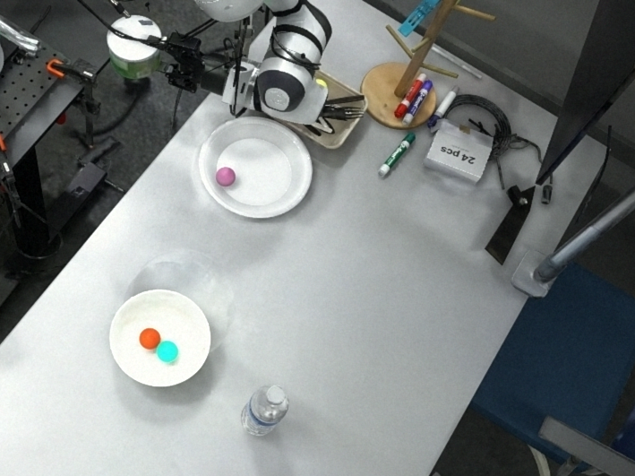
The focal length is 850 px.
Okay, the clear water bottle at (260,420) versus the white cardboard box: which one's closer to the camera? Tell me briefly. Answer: It looks like the clear water bottle is nearer.
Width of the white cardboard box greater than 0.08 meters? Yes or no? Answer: yes
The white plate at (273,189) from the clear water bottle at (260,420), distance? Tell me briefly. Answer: Around 0.51 meters.
